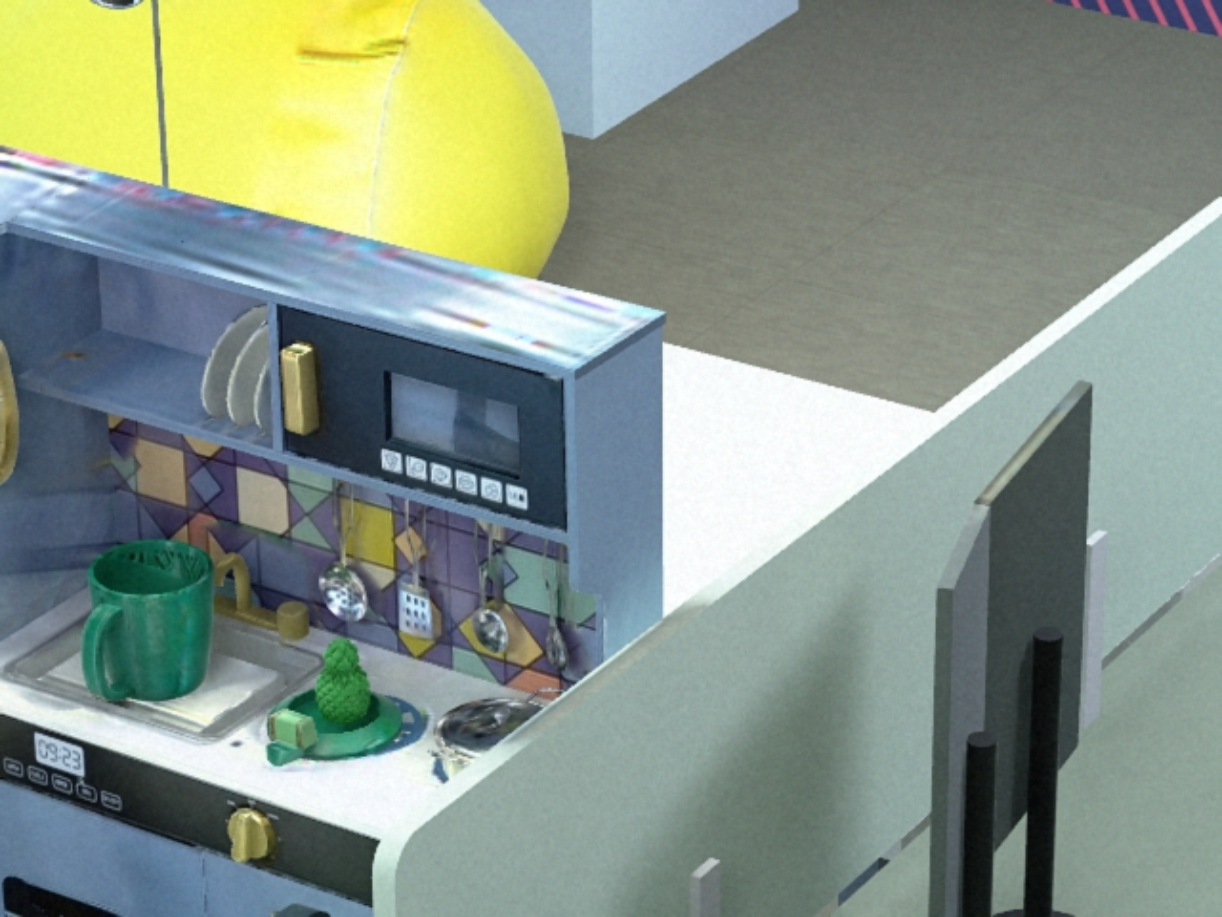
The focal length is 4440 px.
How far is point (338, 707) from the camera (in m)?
3.382
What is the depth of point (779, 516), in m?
4.354
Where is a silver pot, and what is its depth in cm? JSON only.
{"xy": [455, 759], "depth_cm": 328.1}
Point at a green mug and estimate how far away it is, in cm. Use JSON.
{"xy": [149, 619], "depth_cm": 341.0}
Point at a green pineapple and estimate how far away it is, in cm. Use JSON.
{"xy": [340, 681], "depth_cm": 337.8}
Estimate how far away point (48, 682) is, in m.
3.487
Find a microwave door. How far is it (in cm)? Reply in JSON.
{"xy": [451, 430], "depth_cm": 325.7}
